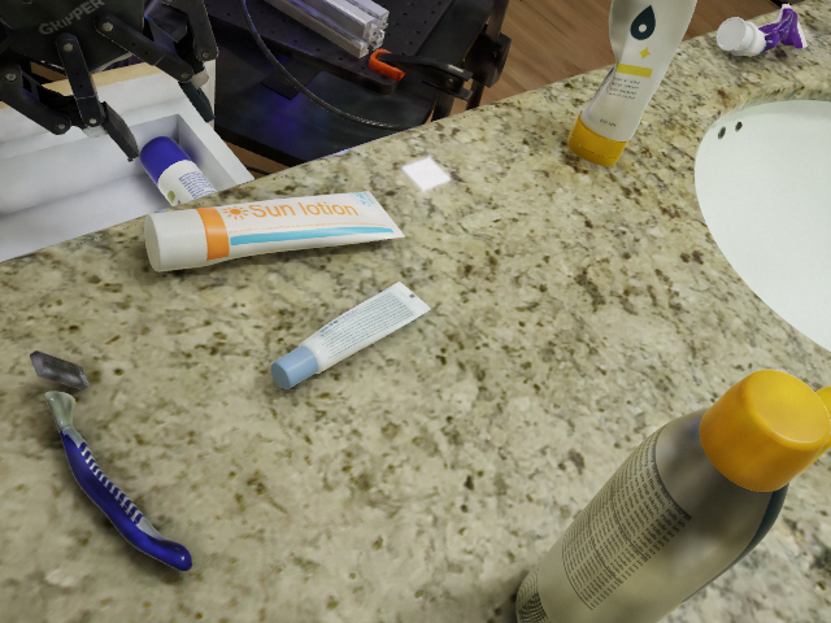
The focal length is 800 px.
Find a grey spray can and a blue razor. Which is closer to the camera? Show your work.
Grey spray can: pixel (601, 558), depth ≈ 30.4 cm
Blue razor: pixel (140, 537), depth ≈ 35.5 cm
Depths: 30.4 < 35.5
Answer: grey spray can
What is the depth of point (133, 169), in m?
0.680
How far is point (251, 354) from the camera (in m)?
0.446
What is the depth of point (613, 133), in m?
0.603
